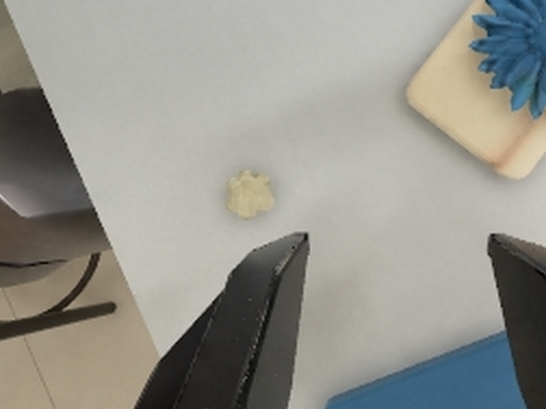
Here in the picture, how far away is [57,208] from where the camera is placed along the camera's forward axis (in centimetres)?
24.3

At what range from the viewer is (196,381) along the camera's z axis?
2.34 inches

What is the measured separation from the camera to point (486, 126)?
0.142 m

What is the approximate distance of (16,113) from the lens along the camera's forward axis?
9.72 inches

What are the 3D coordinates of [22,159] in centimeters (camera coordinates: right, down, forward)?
(-11.0, -2.4, 24.0)

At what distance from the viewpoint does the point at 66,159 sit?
0.820ft

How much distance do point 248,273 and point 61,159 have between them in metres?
0.201

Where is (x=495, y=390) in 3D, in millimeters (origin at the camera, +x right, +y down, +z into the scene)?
(78, 65, 145)

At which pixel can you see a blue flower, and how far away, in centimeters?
[544,20], 12.7 centimeters

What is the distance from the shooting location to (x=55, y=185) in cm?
24.4

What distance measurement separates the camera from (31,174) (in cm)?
24.0

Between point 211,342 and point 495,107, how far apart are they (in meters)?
0.128

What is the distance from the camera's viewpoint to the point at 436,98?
0.146 metres

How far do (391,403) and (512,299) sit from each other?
0.087 metres
